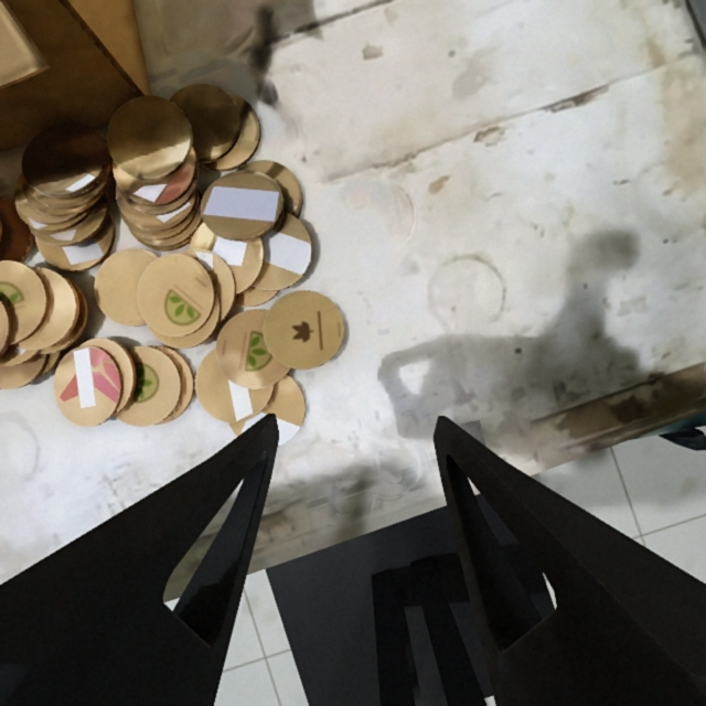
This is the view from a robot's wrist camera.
real distance the disc at (55, 228) to the spot at (250, 245): 5.2 inches.
the disc at (55, 228) depth from viewpoint: 6.5 inches.
sensor-to-spot at (238, 397) distance: 6.6 inches.
